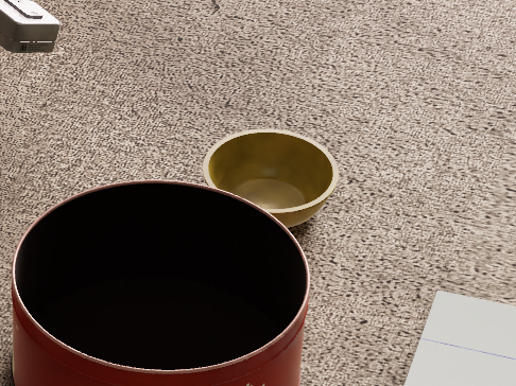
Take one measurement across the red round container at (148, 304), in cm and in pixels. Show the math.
Physical span ≈ 20.3 cm
Edges: (12, 323), (304, 326)
Apparent span = √((304 − 12)² + (326 − 323)²) = 292 px
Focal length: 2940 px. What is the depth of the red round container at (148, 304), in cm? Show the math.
Distance = focal length × physical span / apparent span = 2940 × 20.3 / 292 = 204.4 cm
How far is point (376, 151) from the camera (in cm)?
233.2
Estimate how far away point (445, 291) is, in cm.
220.2
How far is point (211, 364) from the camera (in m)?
2.13
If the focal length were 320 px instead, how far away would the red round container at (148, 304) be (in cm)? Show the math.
Distance = focal length × physical span / apparent span = 320 × 20.3 / 292 = 22.2 cm
